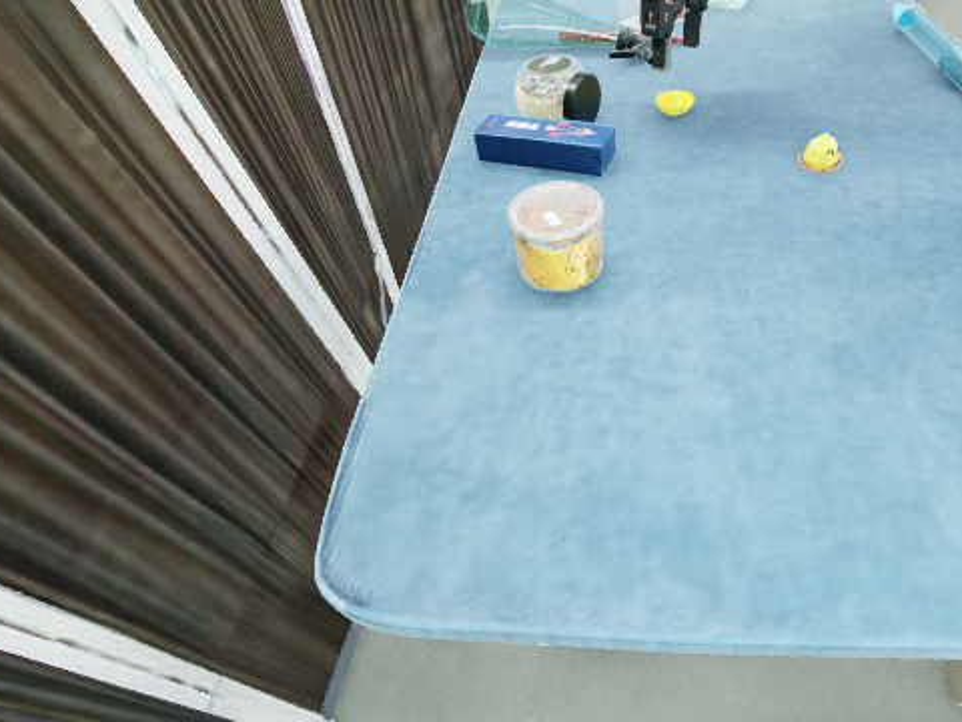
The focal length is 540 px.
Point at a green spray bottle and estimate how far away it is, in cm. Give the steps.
Pixel: (508, 19)
Edge pixels: (467, 25), (608, 25)
Size in the image = 608 - 467 = 141 px
Actual size ≈ 22.4 cm
Distance = focal length * actual size / size in the image = 540 * 22.4 / 141 = 85.8 cm
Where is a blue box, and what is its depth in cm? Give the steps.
Pixel: (544, 145)
Edge pixels: (473, 135), (615, 151)
Size in the image = sqrt((615 - 473)^2 + (151 - 135)^2) = 143 px
Actual size ≈ 17.1 cm
Distance = focal length * actual size / size in the image = 540 * 17.1 / 143 = 64.6 cm
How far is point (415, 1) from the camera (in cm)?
111.7
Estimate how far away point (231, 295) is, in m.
0.676
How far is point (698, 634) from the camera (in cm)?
31.1
